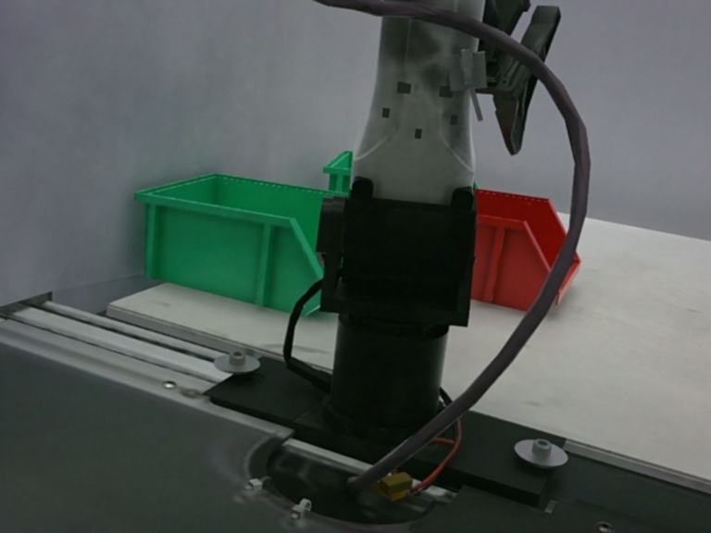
Prompt: Pick the farther one: the spot at pixel (642, 69) or the spot at pixel (492, 266).
Response: The spot at pixel (642, 69).

Prompt: Pick the farther one: the spot at pixel (533, 351) or the spot at pixel (627, 514).
Response: The spot at pixel (533, 351).

Prompt: Pick the farther one: the spot at pixel (708, 407) or the spot at pixel (505, 276).
Response: The spot at pixel (505, 276).

Prompt: Depth of the spot at pixel (49, 42) from the viewer? Round it.
Response: 59 centimetres.

